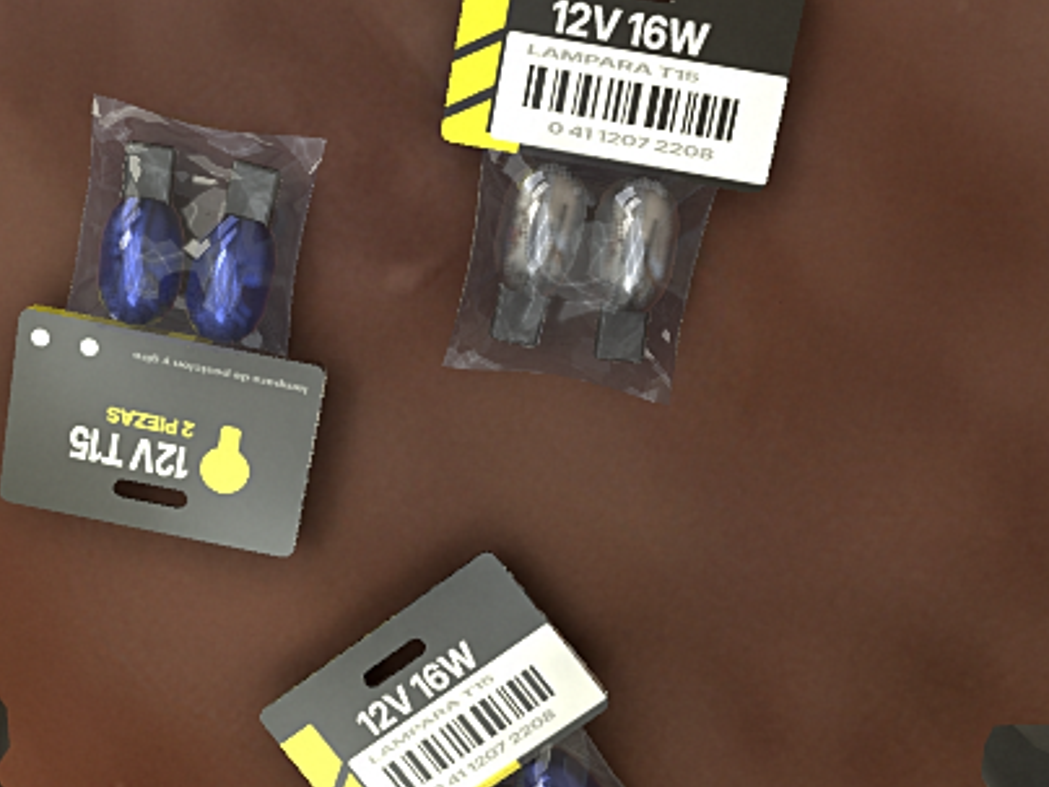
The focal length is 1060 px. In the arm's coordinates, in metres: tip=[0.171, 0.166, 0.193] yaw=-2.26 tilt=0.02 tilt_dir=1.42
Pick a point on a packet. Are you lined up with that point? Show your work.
Packet: pixel (619, 99)
Where the gripper would land: (471, 388)
Offset right in the picture ≈ 0.025 m
Offset up in the picture ≈ 0.055 m
Picture right, in the arm's axes = (cos(yaw), sin(yaw)) = (cos(-2.26), sin(-2.26)) = (-0.636, -0.772)
Picture up, in the arm's axes = (-sin(yaw), cos(yaw)) = (0.772, -0.636)
Move = offset right × picture right + offset up × picture up = 0.025 × (-0.636, -0.772) + 0.055 × (0.772, -0.636) = (0.027, -0.054) m
Goal = tip + move = (0.171, 0.166) + (0.027, -0.054) = (0.198, 0.112) m
Length of the move = √(0.027² + (-0.054)²) = 0.060 m
Lined up (within 0.02 m)? 0.060 ≥ 0.02, so no
